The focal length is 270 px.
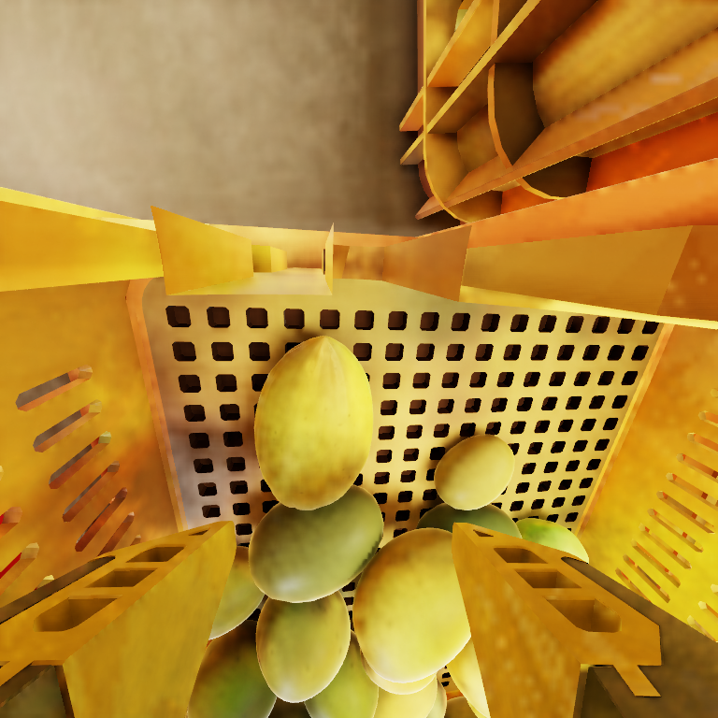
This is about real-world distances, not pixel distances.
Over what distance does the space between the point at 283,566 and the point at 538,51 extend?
21.1cm

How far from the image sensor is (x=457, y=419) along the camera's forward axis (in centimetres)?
18.5

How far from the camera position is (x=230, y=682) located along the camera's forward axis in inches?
7.07

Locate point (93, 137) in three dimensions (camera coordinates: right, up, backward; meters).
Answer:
(-0.115, 0.096, -0.119)

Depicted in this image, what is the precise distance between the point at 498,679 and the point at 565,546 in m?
0.182

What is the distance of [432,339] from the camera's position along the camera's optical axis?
6.43 inches

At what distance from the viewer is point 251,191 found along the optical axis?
133 mm

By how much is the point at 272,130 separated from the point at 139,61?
0.055m

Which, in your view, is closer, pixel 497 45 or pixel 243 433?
pixel 497 45

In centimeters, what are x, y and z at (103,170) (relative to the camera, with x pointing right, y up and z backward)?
(-11.5, 8.5, -12.3)

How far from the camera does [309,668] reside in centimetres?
16.3

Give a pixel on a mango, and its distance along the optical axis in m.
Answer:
(326, 409), 0.113 m

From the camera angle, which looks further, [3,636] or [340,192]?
[340,192]

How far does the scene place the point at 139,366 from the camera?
14.2 centimetres

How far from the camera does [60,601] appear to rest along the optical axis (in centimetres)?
5.6

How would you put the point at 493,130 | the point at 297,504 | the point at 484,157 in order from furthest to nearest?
the point at 297,504
the point at 484,157
the point at 493,130

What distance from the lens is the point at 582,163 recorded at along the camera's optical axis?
0.252 ft

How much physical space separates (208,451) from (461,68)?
0.212m
